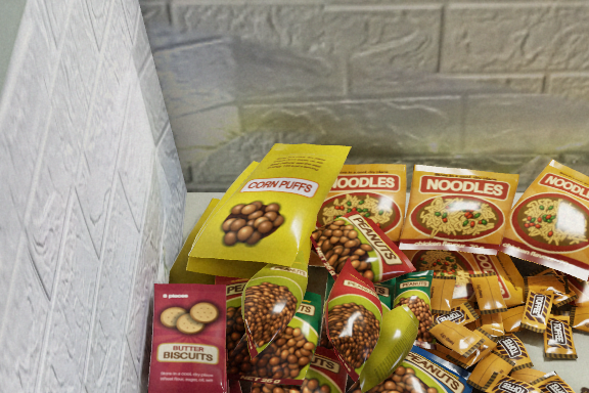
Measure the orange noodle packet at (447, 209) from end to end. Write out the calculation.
True size ≈ 9.8 cm
Endpoints: (408, 206), (508, 216)
Size in the image = √((508 - 408)² + (216 - 206)²) = 100 px
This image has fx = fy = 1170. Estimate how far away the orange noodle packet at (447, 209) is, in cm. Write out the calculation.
Distance from the camera = focal length × true size / size in the image = 1170 × 9.8 / 100 = 114.7 cm
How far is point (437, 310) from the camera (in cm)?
109.8
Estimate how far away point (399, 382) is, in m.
1.039
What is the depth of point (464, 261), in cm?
115.0
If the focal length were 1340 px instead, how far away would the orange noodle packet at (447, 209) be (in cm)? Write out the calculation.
Distance from the camera = focal length × true size / size in the image = 1340 × 9.8 / 100 = 131.3 cm
